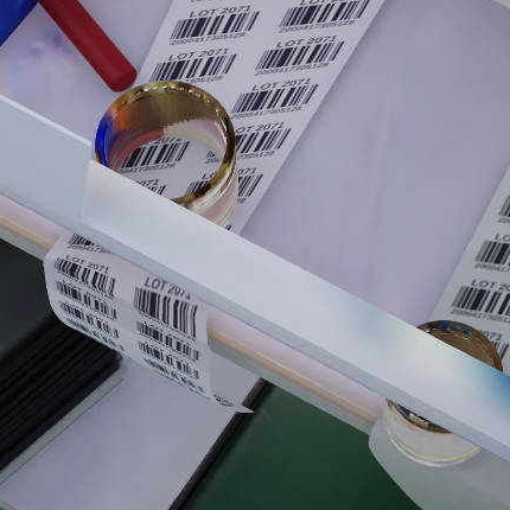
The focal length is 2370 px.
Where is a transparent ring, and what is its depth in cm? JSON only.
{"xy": [186, 116], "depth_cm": 128.6}
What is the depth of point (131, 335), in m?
1.33
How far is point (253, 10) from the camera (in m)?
1.34
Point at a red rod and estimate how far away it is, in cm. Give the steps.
Location: (121, 68)
Opposite edges: (70, 40), (94, 20)
Apparent span = √((94 - 70)² + (40 - 20)²) = 31 px
Real span ≈ 1.8 cm
Distance = focal length · real span / apparent span = 2370 · 1.8 / 31 = 137.6 cm
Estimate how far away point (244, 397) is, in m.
1.85
